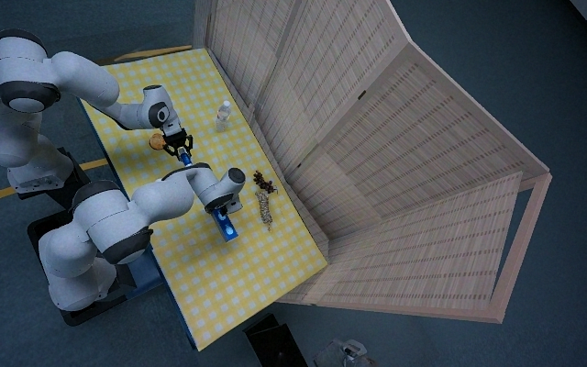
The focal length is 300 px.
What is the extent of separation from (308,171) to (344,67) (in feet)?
2.007

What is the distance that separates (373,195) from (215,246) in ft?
2.534

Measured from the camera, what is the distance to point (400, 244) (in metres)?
1.124

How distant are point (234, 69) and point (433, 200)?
1348 mm

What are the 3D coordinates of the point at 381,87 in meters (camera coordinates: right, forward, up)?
(0.283, 0.979, 0.310)

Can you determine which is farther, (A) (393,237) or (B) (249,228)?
(B) (249,228)

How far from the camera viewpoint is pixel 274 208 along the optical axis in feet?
5.201

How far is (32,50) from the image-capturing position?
770 mm

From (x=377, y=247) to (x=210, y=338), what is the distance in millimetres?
803

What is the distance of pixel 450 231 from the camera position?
3.026 ft

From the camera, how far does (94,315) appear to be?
1.715m

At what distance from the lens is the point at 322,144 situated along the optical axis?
53.32 inches

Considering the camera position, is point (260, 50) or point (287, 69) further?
point (260, 50)

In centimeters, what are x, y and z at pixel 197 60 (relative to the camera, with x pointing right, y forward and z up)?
(-55.1, 174.2, 70.9)

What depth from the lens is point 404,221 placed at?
1.220m

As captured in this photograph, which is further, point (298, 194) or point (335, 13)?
point (298, 194)

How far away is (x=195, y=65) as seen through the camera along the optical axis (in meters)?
1.725
